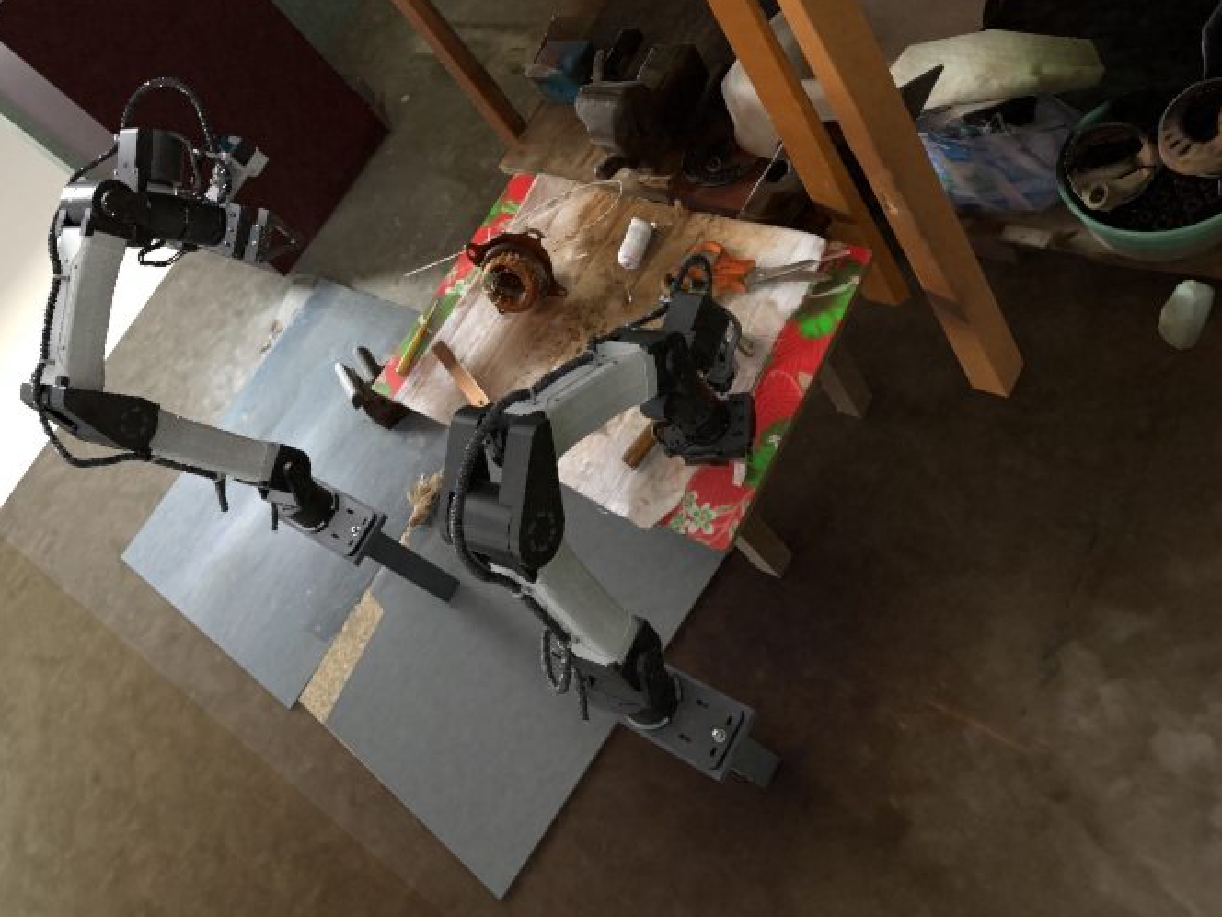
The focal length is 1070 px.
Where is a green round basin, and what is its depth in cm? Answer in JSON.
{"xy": [1167, 243], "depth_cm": 127.3}
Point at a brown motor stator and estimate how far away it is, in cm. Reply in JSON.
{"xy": [516, 262], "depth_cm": 148.5}
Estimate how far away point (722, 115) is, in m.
1.722
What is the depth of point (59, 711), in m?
2.126
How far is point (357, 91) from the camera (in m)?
2.473
